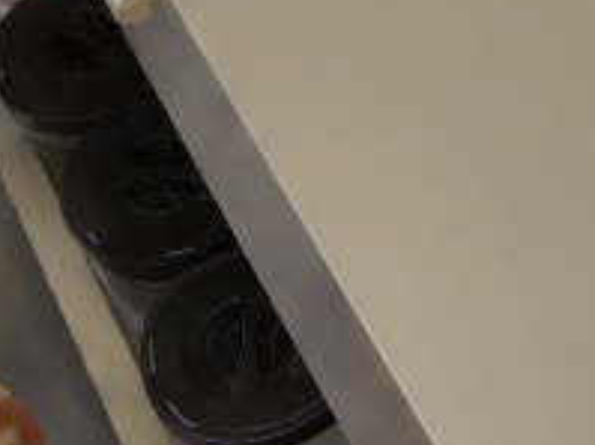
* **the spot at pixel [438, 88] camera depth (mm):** 608
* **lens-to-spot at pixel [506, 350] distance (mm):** 530
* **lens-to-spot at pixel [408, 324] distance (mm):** 534
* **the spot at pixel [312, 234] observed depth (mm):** 557
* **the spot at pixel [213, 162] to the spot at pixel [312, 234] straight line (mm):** 149
